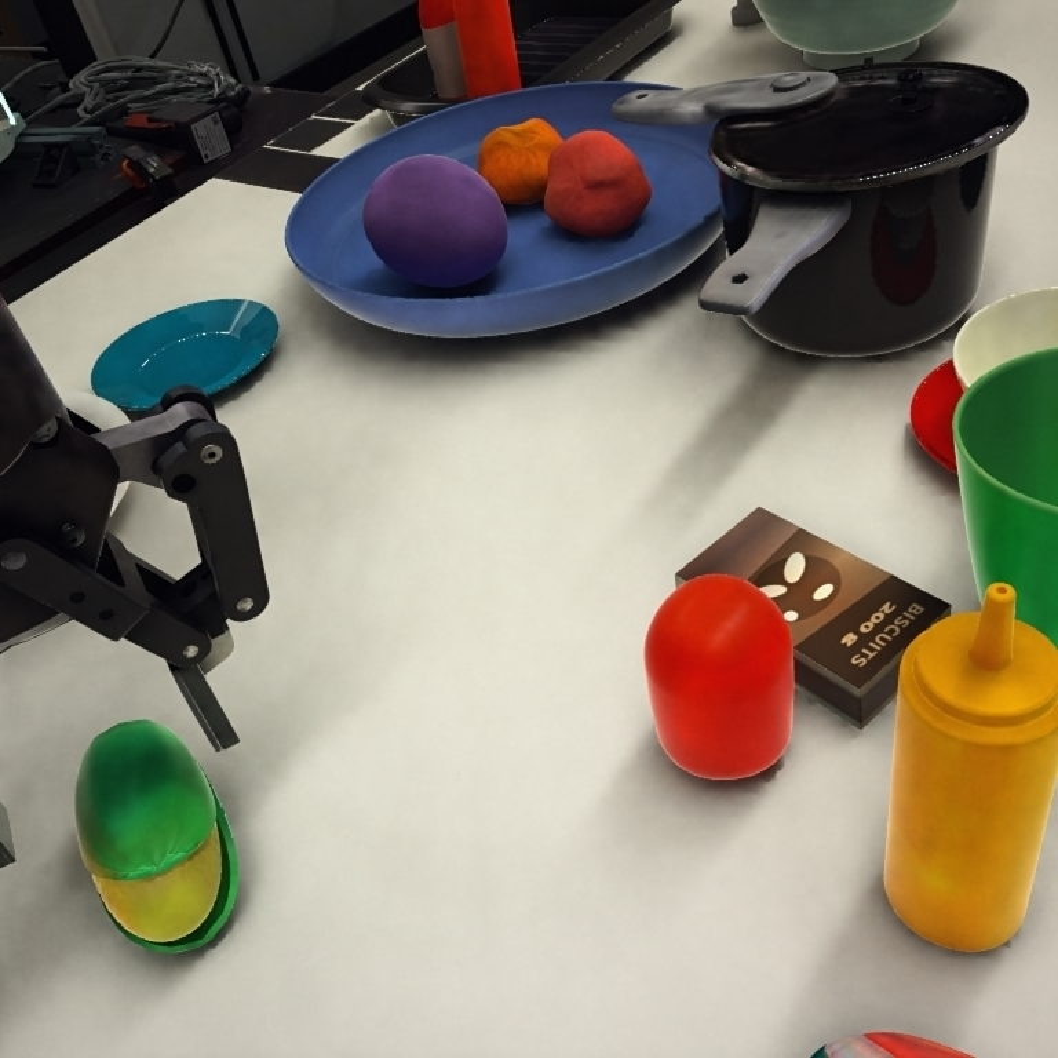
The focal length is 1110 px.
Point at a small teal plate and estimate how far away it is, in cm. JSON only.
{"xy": [201, 360], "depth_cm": 57.3}
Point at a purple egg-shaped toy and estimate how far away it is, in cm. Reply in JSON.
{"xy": [412, 201], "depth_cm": 53.2}
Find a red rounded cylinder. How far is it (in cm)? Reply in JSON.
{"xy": [729, 683], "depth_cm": 29.0}
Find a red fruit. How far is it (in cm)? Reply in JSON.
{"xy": [590, 167], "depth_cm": 55.4}
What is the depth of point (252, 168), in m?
0.766
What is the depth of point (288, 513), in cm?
46.6
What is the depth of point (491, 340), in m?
0.539
